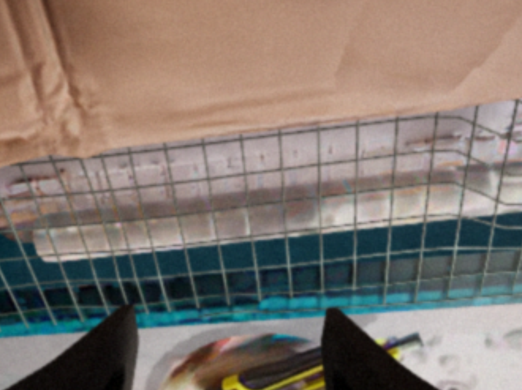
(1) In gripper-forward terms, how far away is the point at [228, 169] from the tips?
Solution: Moving straight along its axis, the tool tip reaches the level of the point at [228, 169] after 14.0 cm.
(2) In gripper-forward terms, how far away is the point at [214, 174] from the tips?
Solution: Moving straight along its axis, the tool tip reaches the level of the point at [214, 174] after 14.0 cm.
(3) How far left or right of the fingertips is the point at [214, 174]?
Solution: To be in line with the point at [214, 174], the fingertips should slide 1.2 cm left.
